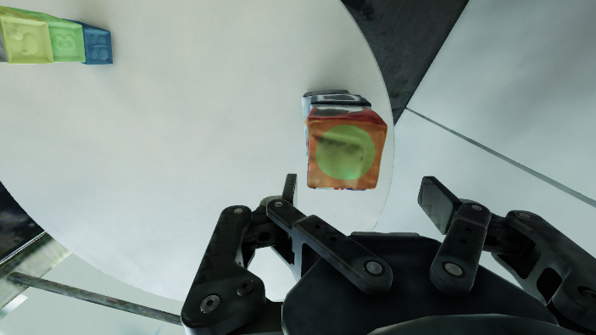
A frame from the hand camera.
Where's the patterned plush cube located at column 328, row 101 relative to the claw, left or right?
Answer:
Left.
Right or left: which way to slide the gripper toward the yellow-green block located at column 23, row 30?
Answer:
Left.
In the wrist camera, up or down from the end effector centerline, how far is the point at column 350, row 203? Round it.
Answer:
Down 22 centimeters.
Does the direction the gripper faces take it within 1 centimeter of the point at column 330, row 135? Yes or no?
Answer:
No.
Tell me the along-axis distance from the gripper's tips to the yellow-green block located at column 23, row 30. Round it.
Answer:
18 centimeters.
